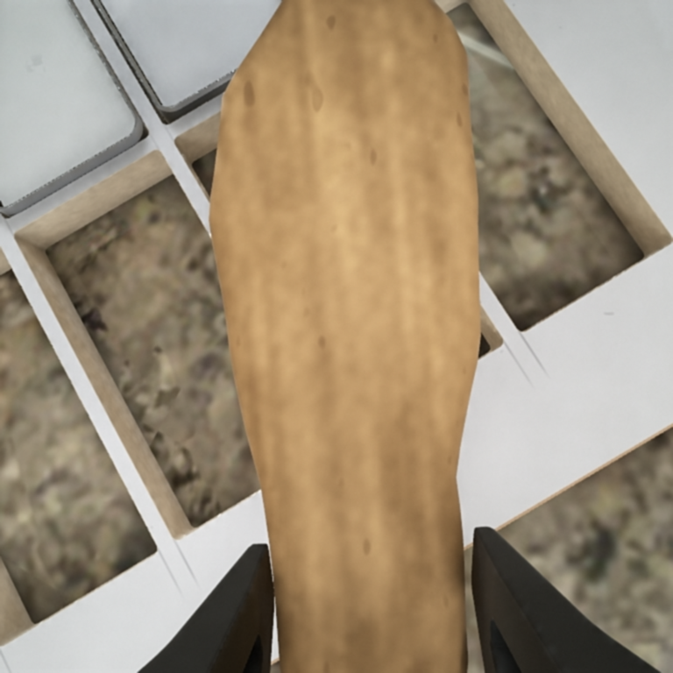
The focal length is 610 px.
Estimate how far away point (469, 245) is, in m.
0.104
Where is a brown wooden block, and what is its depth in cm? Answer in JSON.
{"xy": [357, 404], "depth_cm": 9.8}
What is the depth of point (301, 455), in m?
0.098
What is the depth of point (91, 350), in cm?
19.3
